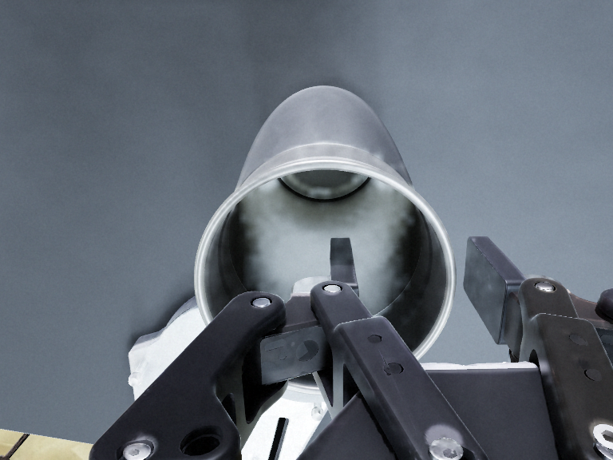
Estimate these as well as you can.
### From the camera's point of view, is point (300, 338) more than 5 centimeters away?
Yes

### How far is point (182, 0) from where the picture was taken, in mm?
About 324 millimeters

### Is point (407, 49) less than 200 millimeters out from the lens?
No

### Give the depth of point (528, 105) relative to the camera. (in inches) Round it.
About 13 inches

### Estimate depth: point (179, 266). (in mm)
About 401 millimeters

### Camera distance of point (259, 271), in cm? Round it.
About 22 centimeters

